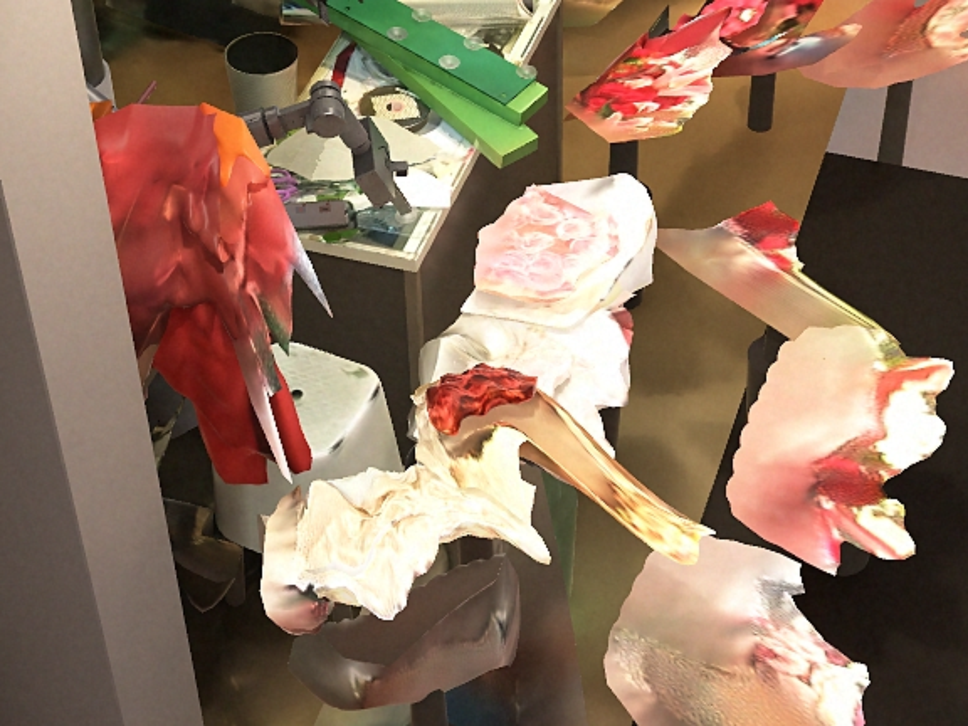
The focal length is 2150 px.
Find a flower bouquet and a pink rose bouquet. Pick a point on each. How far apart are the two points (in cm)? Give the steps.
Flower bouquet: pixel (644, 88), depth ≈ 468.1 cm
Pink rose bouquet: pixel (597, 227), depth ≈ 437.2 cm
Gap in the image plane ≈ 33.7 cm
Depth gap = 468.1 - 437.2 = 30.9 cm
Straight-line distance = sqrt(gap in the image plane^2 + depth gap^2) = sqrt(33.7^2 + 30.9^2) = 45.7 cm
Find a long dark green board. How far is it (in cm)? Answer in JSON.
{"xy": [493, 76], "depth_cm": 439.5}
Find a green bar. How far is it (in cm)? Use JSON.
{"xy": [521, 110], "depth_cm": 434.6}
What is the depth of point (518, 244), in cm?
433.5
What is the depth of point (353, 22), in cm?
447.7
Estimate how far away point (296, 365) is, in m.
4.175
